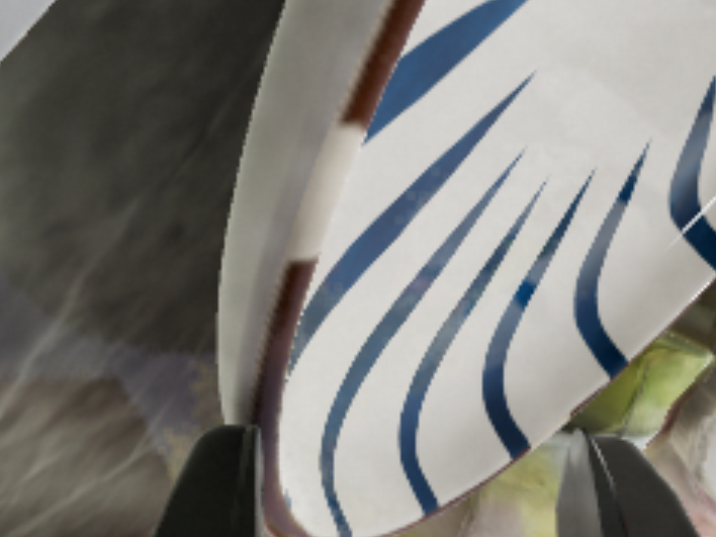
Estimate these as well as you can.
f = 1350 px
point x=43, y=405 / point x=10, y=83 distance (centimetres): 4.2
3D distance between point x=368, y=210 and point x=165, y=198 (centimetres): 2.0
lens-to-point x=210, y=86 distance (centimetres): 10.5
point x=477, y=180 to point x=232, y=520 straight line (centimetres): 6.4
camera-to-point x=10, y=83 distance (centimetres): 8.6
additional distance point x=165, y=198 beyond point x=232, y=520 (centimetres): 2.3
